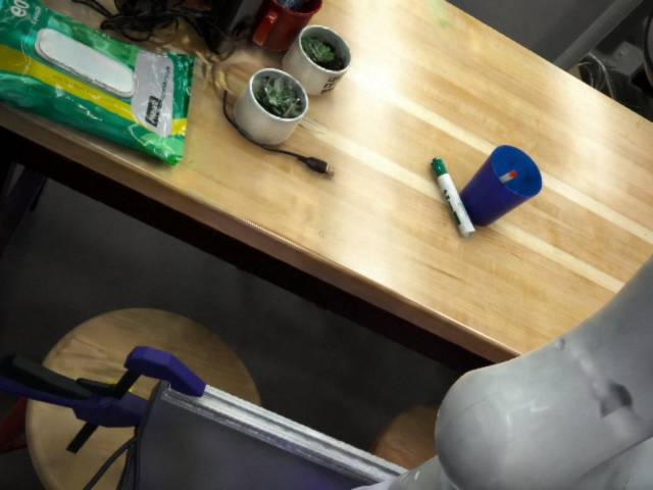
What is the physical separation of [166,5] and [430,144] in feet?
1.340

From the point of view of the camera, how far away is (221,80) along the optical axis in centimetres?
116.7

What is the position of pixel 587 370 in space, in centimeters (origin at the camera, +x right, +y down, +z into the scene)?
(18.5, 8.9, 64.3)

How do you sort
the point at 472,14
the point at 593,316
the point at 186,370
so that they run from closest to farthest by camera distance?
the point at 593,316
the point at 186,370
the point at 472,14

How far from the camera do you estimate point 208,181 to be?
1078mm

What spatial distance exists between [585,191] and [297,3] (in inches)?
21.12

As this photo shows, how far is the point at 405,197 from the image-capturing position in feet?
3.988

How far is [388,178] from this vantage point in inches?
47.97

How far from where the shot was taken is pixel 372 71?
1310 millimetres

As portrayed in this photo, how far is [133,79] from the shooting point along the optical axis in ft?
3.483

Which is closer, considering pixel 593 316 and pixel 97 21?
pixel 593 316

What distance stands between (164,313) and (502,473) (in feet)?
2.553

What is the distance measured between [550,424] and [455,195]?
2.048 ft

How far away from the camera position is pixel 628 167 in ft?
4.871

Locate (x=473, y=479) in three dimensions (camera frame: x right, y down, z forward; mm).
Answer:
(107, 170, 657)

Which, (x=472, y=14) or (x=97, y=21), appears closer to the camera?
(x=97, y=21)

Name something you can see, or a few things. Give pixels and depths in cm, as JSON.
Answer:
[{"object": "white marker", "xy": [460, 214], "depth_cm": 122.4}, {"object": "black usb cable", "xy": [323, 168], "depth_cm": 115.9}, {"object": "blue cup", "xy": [488, 208], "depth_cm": 121.3}, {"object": "white succulent pot", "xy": [288, 103], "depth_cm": 111.9}]

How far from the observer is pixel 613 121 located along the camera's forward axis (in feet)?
5.023
